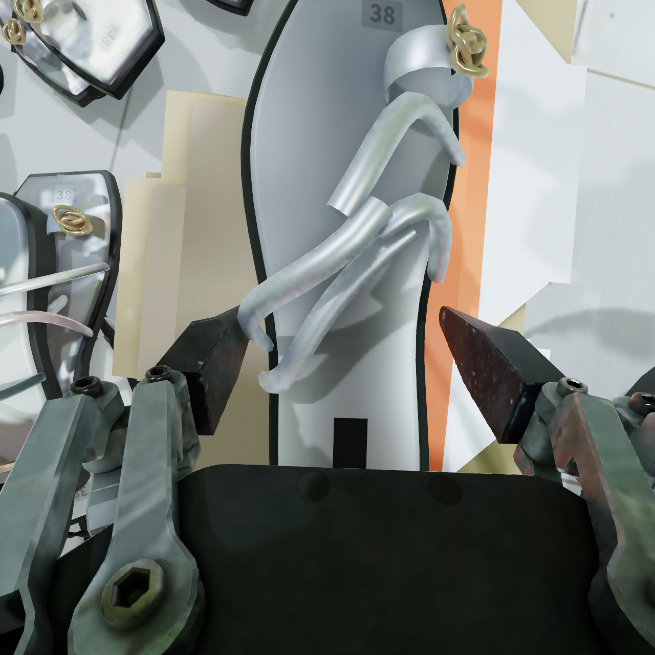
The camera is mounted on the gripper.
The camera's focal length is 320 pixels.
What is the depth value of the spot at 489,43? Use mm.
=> 236 millimetres.
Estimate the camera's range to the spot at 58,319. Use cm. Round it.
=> 20 centimetres.
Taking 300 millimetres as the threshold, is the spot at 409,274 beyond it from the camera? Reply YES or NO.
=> NO.
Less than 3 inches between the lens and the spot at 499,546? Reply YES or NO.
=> YES.
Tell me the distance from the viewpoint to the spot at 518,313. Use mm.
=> 243 millimetres.
